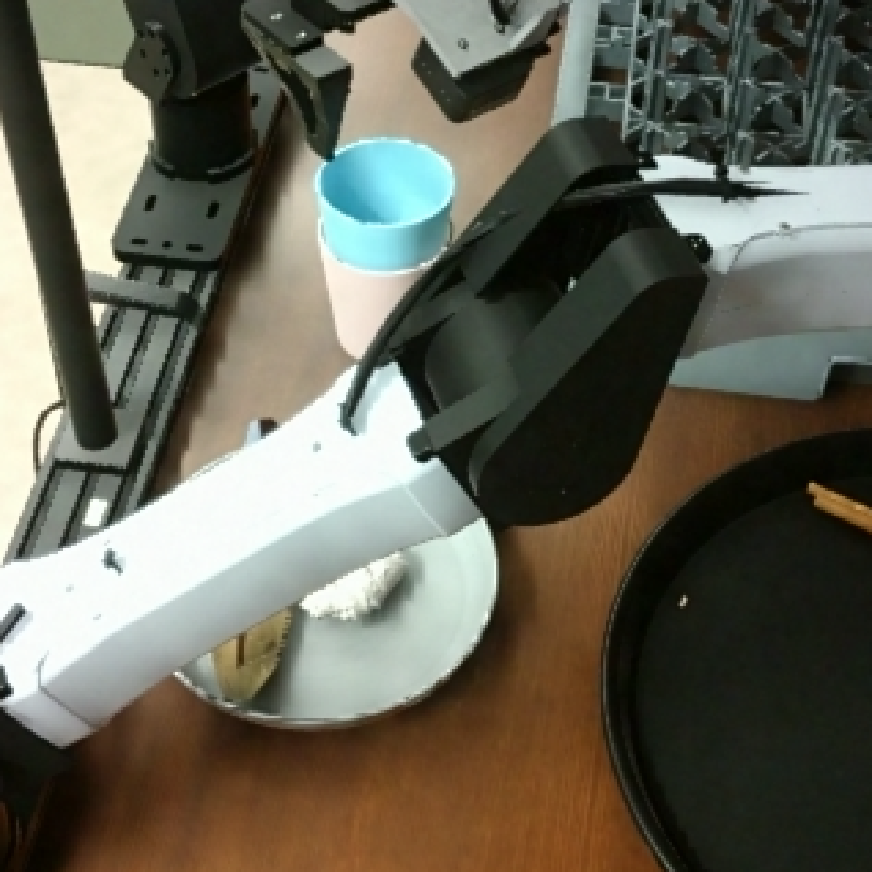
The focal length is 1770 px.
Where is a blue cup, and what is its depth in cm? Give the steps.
Position in the image: (393, 198)
Edge pixels: (321, 205), (452, 205)
Apparent span = 452 - 321 = 131 px
Physical span ≈ 7.0 cm
Distance from the camera = focal length × physical span / apparent span = 1770 × 7.0 / 131 = 94.6 cm
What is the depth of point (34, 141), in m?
0.803
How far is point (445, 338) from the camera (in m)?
0.667
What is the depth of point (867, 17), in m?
1.243
